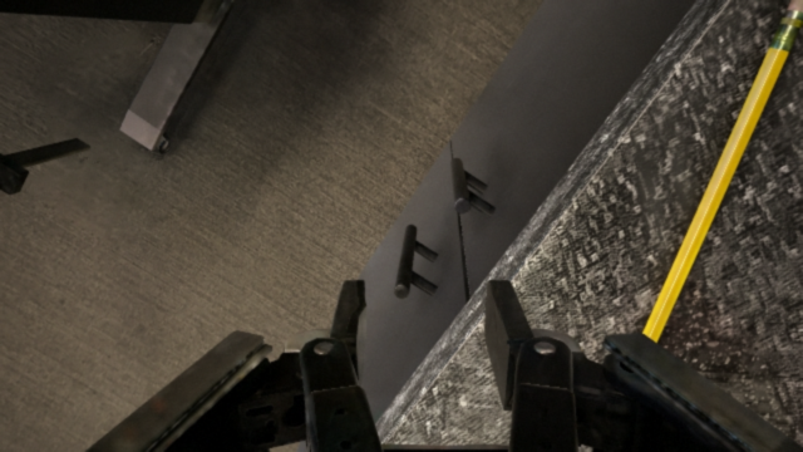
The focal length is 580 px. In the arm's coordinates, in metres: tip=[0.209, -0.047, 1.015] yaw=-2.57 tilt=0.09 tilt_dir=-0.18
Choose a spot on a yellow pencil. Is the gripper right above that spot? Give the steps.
Yellow pencil: pixel (730, 163)
Spot straight below the gripper: (438, 91)
Offset right in the picture: about 0.130 m
Offset up in the picture: about 0.030 m (measured parallel to the ground, though from here the point appears below the landing spot)
Picture right, in the arm's axes = (cos(yaw), sin(yaw)) = (cos(-2.57), sin(-2.57)) = (-0.841, -0.541)
Picture up, in the arm's axes = (-sin(yaw), cos(yaw)) = (0.541, -0.841)
Move = offset right * picture right + offset up * picture up = 0.130 * (-0.841, -0.541) + 0.030 * (0.541, -0.841) = (-0.093, -0.096) m
Target = tip + move = (0.209, -0.047) + (-0.093, -0.096) = (0.116, -0.143) m
Length of the move = sqrt((-0.093)^2 + (-0.096)^2) = 0.134 m
Lined up (within 0.02 m)? 0.134 >= 0.02, so no
